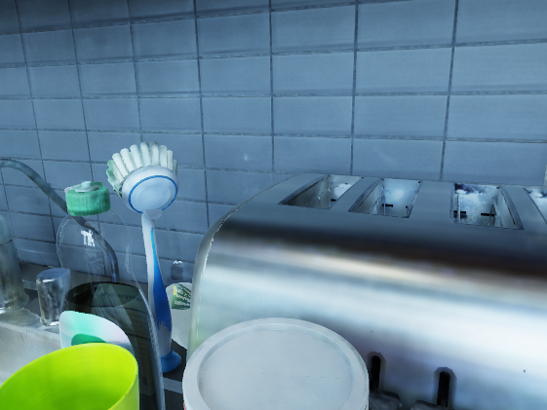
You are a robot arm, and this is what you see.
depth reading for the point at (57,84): 23 inches.
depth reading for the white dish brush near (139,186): 13 inches.
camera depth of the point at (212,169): 21 inches.
